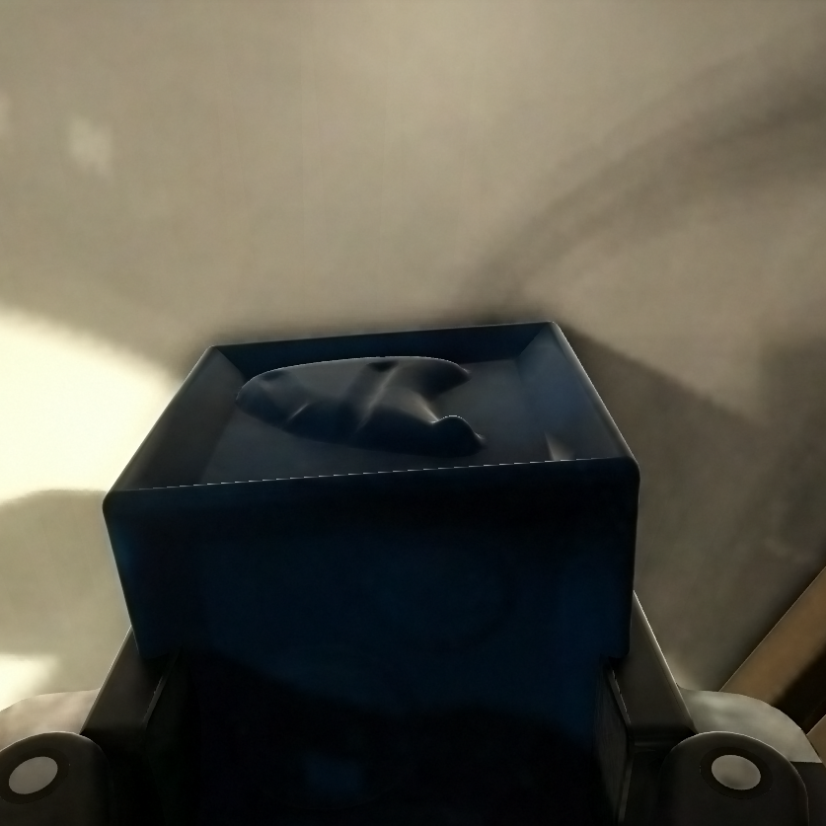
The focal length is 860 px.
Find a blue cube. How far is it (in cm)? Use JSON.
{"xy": [330, 508], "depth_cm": 8.7}
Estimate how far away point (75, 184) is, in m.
0.123
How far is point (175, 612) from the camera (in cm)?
9.4
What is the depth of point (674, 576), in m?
0.153
